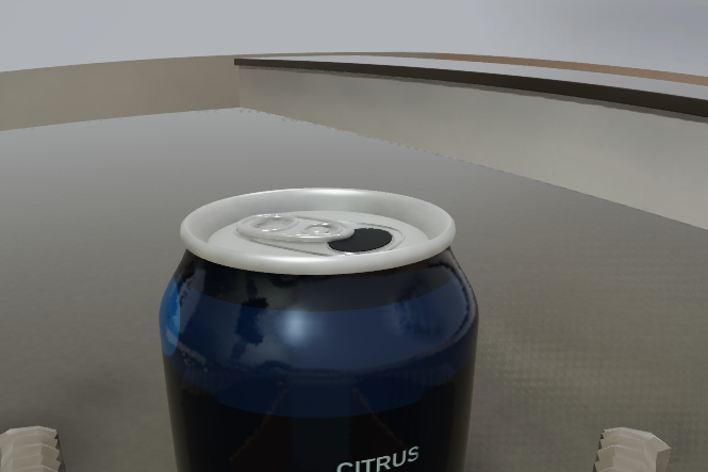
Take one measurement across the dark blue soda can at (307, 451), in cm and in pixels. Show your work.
Actual size ≈ 5.9 cm
Edge pixels: (174, 451), (467, 451)
Size in pixels = 467 − 174 = 293 px
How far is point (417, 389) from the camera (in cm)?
11.8
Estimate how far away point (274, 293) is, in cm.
11.4
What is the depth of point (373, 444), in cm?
11.7
